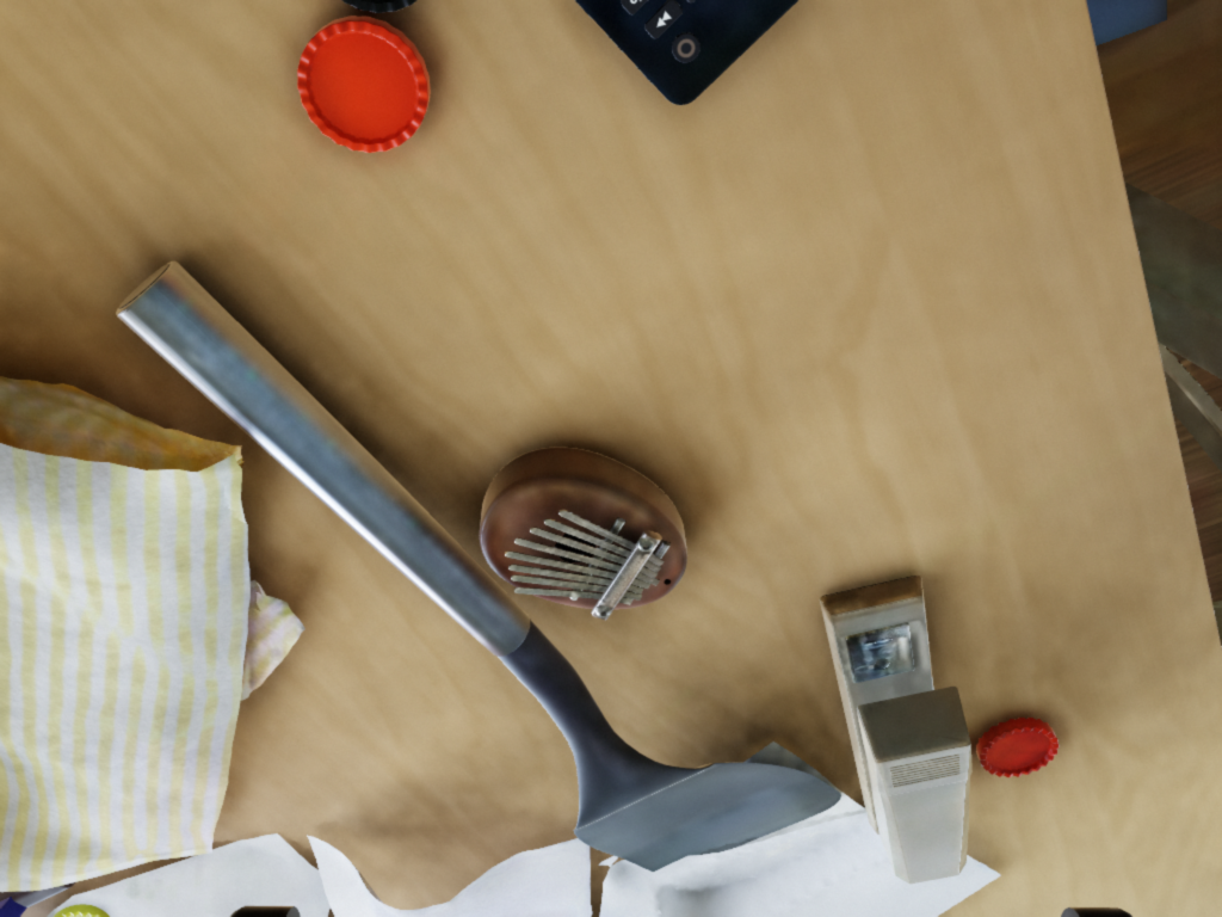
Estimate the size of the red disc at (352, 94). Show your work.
Physical size ~ 3.2 cm
Opposite edges: (319, 128), (409, 39)
Size in the image = sqrt((409 - 319)**2 + (128 - 39)**2) = 127 px
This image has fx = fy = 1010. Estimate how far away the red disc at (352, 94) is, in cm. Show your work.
Distance from the camera = focal length * physical size / size in the image = 1010 * 3.2 / 127 = 25.4 cm
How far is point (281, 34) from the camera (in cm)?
24.8
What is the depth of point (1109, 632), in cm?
38.3
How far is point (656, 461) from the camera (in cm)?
32.8
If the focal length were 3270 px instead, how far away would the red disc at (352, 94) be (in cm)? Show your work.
Distance from the camera = focal length * physical size / size in the image = 3270 * 3.2 / 127 = 82.4 cm
